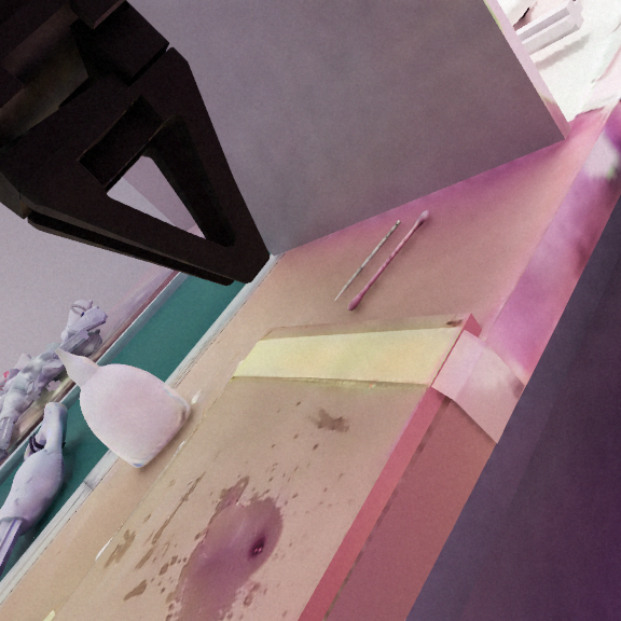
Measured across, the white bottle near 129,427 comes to 2.3 inches.
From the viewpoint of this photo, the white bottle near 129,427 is 13.3 inches away.
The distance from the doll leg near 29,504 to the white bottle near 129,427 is 8.0 inches.
